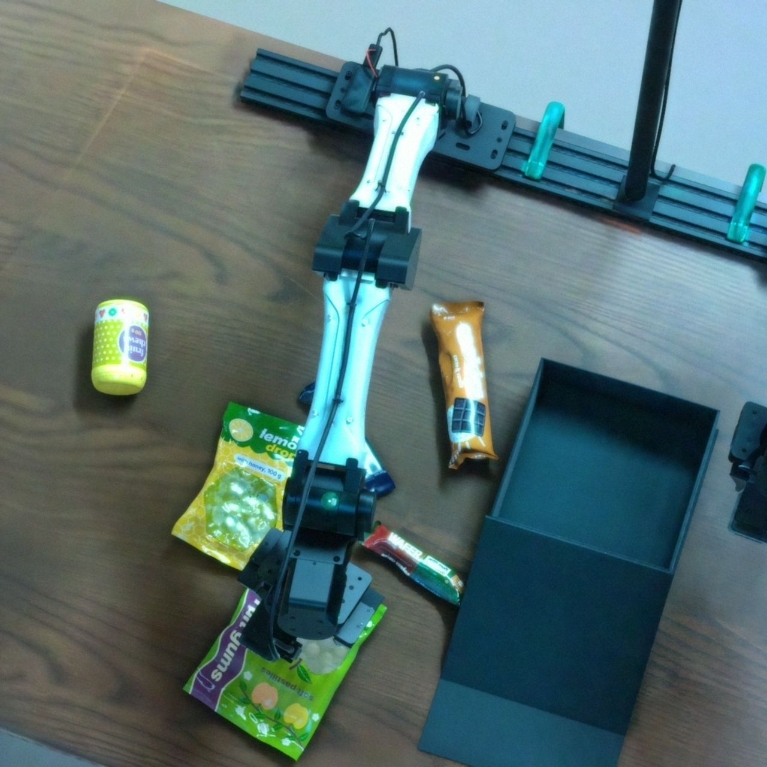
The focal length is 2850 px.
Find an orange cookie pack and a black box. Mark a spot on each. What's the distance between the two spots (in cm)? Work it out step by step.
Orange cookie pack: pixel (474, 417), depth ≈ 300.7 cm
Black box: pixel (544, 562), depth ≈ 293.2 cm
Gap in the image plane ≈ 16.3 cm
Depth gap = 300.7 - 293.2 = 7.5 cm
Straight-line distance = sqrt(gap in the image plane^2 + depth gap^2) = sqrt(16.3^2 + 7.5^2) = 17.9 cm
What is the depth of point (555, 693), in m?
2.954
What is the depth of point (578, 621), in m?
2.936
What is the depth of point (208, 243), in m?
3.113
